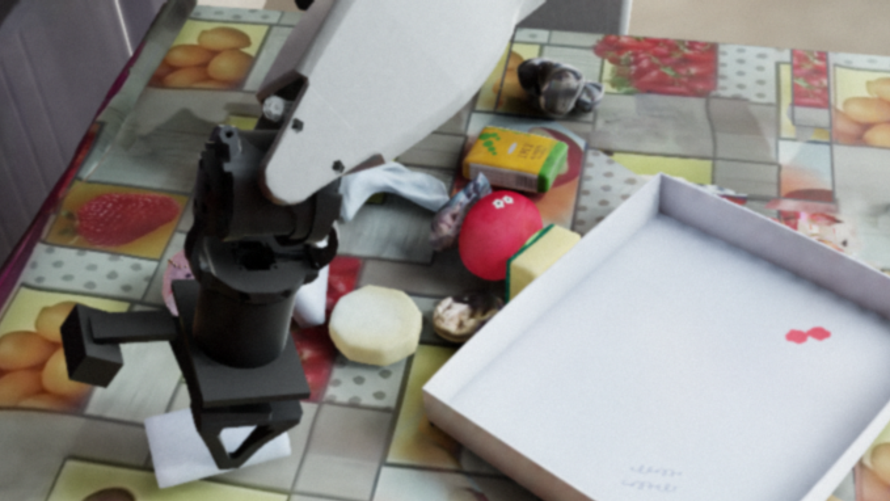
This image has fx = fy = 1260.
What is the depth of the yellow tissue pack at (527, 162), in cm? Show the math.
True span ≈ 7.8 cm
Edges: (469, 151), (560, 169)
Apparent span = sqrt((560 - 469)^2 + (169 - 151)^2) = 93 px
Distance = focal length * true span / apparent span = 1260 * 7.8 / 93 = 105.7 cm
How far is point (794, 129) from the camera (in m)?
1.106
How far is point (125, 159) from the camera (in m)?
1.095
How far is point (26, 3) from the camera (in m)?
1.528
